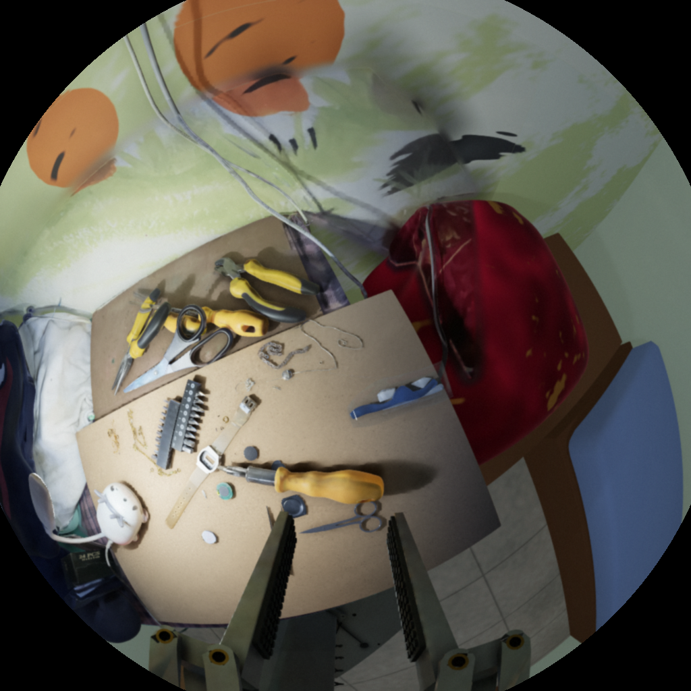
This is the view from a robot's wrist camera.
[request] If I want the fingers aimed exactly at the plain black bit strip at (172, 410), how do I shift them without going forward? (Unit: inches) Format: JSON Use signs: + is right and up.
[reply] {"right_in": -8.0, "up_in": 0.2}
[request] Sideways and up-down adjustment to point the claw at the yellow side cutters at (237, 287)? (Unit: inches) Format: JSON Positive means right and up.
[reply] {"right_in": -5.2, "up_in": 5.9}
[request] How far is the yellow screwdriver at (372, 487) beyond where the jaws currently end, along the gripper axis? (Unit: inches) Format: JSON
[reply] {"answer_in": 4.2}
[request] Along the gripper's pointing direction, how far is the fingertip plane from the yellow side cutters at (237, 287)? (Unit: inches) Format: JSON
[reply] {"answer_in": 8.0}
[request] sideways move needed to align with the watch at (216, 453)? (Unit: inches) Format: JSON Positive means right.
[reply] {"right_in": -5.5}
[request] quick check: the spot at (225, 478) left or right of the tool tip
Format: JSON
[reply] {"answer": "left"}
